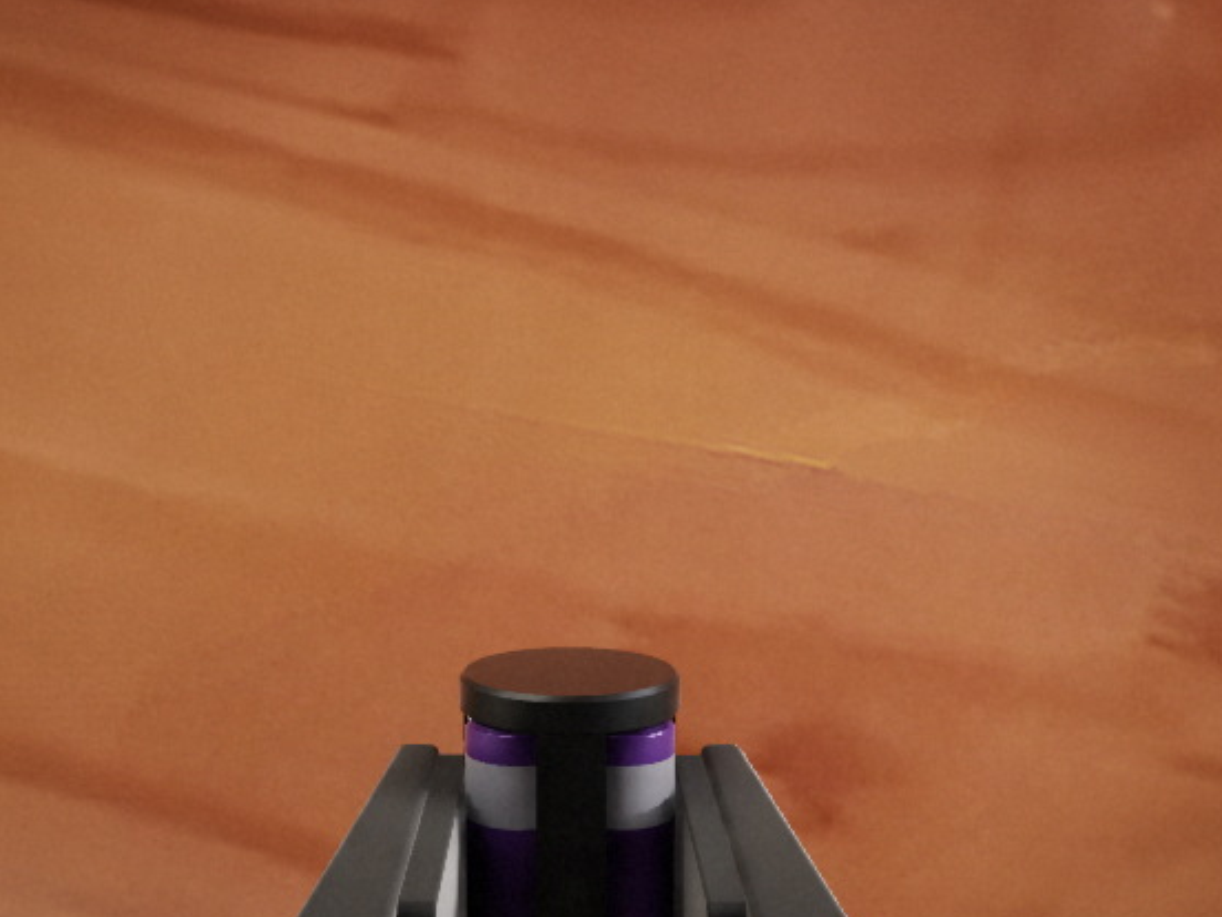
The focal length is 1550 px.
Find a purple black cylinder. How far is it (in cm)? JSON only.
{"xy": [539, 756], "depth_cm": 14.1}
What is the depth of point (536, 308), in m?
0.24
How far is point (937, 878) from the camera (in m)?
0.23
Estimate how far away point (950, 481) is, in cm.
23.4
